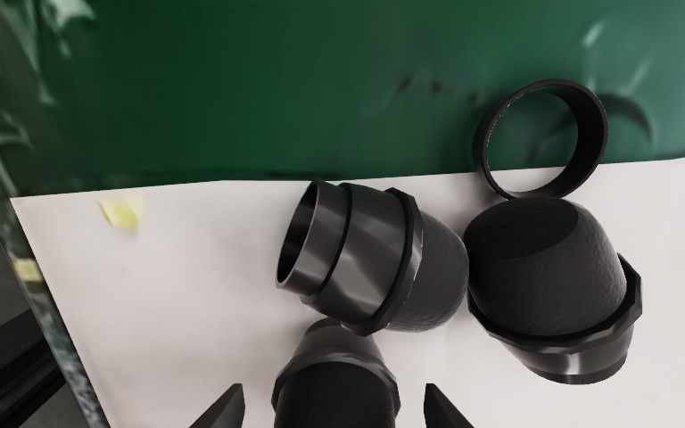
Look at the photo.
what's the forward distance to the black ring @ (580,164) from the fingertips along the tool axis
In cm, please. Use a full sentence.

Measured along the approach axis, the fingertips are short of the black ring @ (580,164) by 2.6 cm.

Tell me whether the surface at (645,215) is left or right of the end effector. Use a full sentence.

With the gripper as reference, the surface at (645,215) sits to the right.

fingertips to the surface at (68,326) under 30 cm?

yes

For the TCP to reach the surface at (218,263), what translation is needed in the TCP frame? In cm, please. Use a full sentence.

The arm brings its fingertips to the surface at (218,263) by translating the gripper 5.4 cm to the left, 3.8 cm up and 3.5 cm forward.

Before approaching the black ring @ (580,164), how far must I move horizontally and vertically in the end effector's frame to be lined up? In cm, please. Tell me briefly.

It's 9.3 cm to the right and 8.5 cm up.

